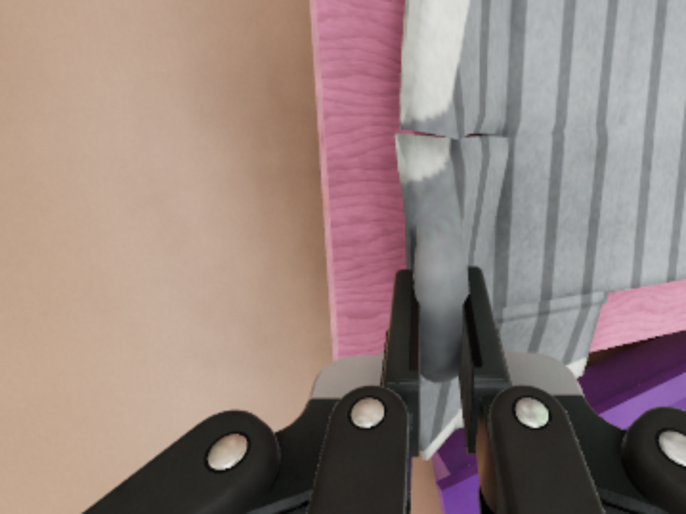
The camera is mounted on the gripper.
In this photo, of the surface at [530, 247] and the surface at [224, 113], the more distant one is the surface at [224, 113].
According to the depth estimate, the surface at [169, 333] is 23.8 cm from the camera.
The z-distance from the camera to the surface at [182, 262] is 23.1 cm.
